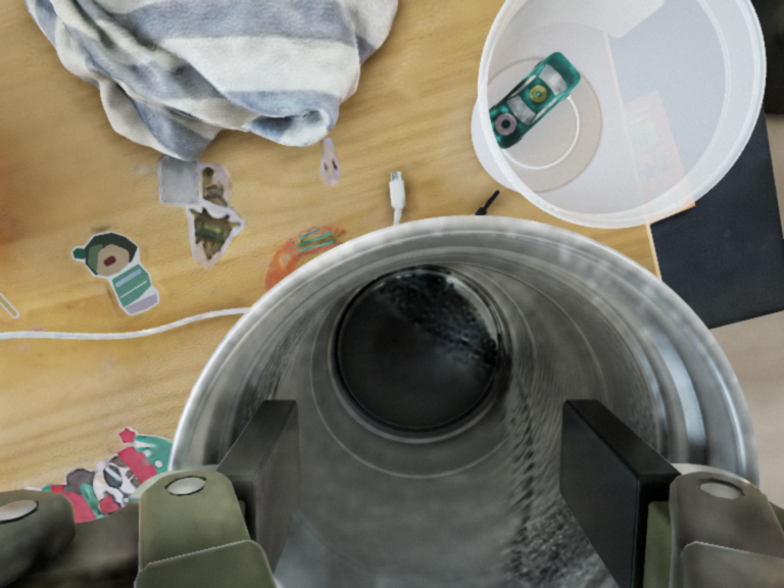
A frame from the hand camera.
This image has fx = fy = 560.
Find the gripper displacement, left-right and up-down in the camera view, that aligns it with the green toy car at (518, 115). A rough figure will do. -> right 7cm, then up 11cm
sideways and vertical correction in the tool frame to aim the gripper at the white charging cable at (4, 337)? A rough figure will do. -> left 23cm, then down 2cm
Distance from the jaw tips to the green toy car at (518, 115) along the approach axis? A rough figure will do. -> 24cm
